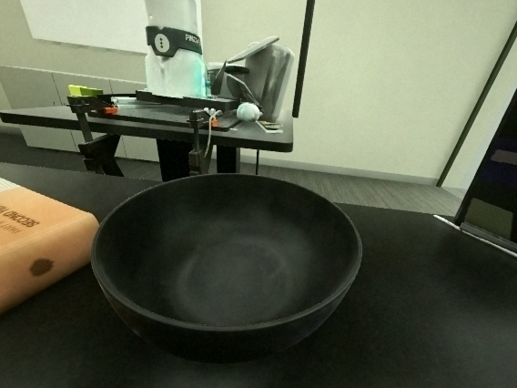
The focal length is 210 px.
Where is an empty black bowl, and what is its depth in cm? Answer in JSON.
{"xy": [231, 278], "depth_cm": 17.9}
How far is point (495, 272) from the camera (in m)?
0.23
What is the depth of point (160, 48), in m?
0.48
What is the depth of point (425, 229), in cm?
30.0
